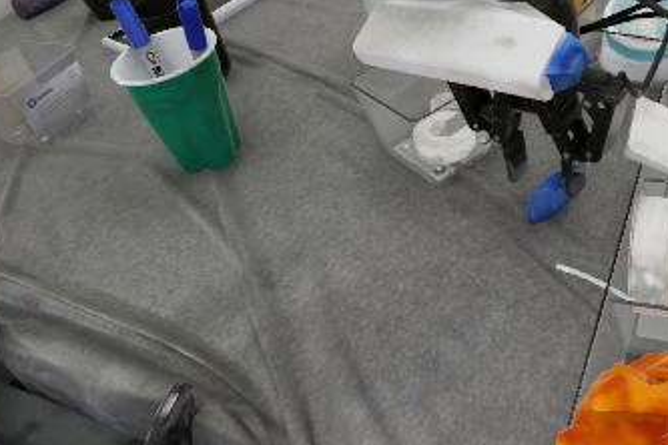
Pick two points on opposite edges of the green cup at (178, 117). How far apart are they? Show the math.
Actual size ≈ 13.7 cm
Edge pixels: (158, 34), (192, 174)
Apparent size = √((192 - 158)² + (174 - 34)²) = 144 px
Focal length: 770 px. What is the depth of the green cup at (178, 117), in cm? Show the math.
Distance = focal length · actual size / apparent size = 770 · 13.7 / 144 = 73.3 cm
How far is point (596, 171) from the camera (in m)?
0.625
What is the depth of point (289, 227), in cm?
65.5
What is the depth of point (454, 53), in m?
0.428
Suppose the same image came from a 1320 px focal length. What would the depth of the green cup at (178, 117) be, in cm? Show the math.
Distance = focal length · actual size / apparent size = 1320 · 13.7 / 144 = 125.6 cm
